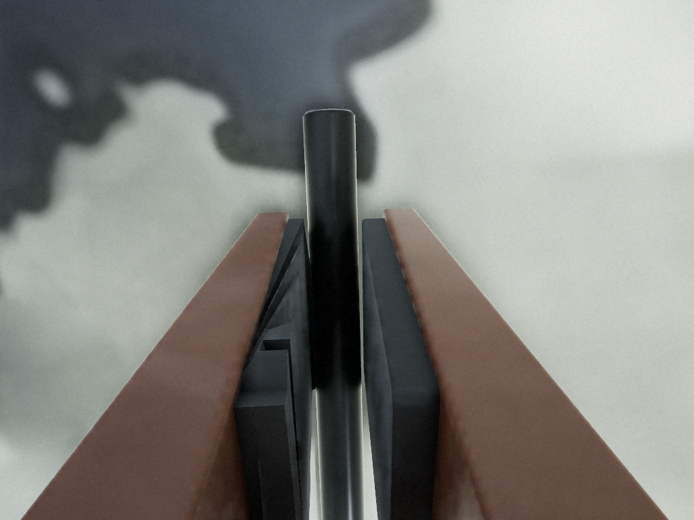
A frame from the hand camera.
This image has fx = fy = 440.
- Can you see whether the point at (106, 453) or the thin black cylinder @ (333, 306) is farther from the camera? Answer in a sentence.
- Ranking the point at (106, 453) and the thin black cylinder @ (333, 306) by depth, the farther comes out as the thin black cylinder @ (333, 306).
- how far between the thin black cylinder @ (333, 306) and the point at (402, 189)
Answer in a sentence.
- The distance of the thin black cylinder @ (333, 306) from the point at (402, 189) is about 0.024 m.
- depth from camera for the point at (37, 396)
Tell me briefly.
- The point at (37, 396) is at a depth of 0.080 m.
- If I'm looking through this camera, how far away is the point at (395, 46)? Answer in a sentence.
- From the viewpoint of this photo, the point at (395, 46) is 0.068 m away.
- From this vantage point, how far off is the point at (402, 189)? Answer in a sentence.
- In camera coordinates, the point at (402, 189) has a depth of 0.072 m.
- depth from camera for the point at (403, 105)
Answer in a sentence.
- The range from the camera to the point at (403, 105) is 0.070 m.
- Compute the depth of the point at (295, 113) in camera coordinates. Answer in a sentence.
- Along the camera's viewing axis, the point at (295, 113) is 0.070 m out.
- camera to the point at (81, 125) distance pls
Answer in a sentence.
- The camera is separated from the point at (81, 125) by 0.070 m.
